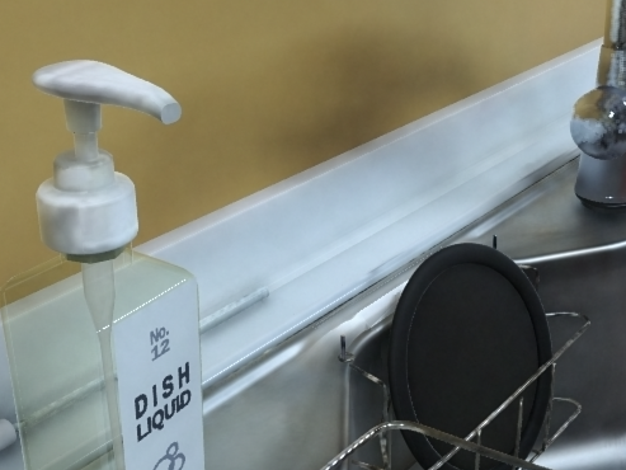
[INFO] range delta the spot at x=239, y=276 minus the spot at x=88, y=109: 26.0cm
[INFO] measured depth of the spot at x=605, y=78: 70.3cm
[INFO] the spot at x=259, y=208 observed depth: 58.9cm
